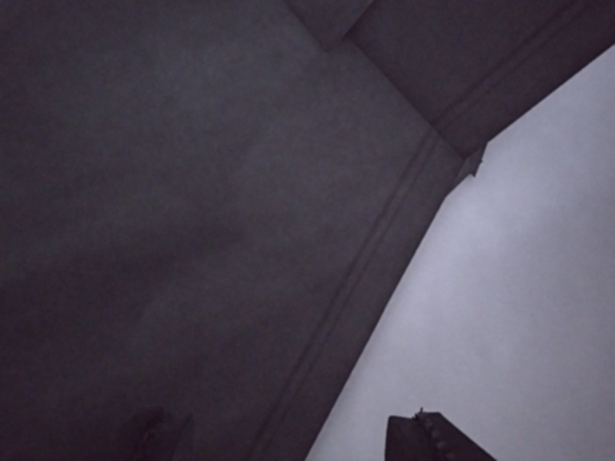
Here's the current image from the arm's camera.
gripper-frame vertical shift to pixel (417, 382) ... Down by 4.7 cm
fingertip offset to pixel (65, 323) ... Left by 5.8 cm; up by 0.1 cm; forward by 4.1 cm
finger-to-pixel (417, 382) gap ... 10.0 cm
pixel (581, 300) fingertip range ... 16.9 cm
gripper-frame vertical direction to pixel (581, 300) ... Down
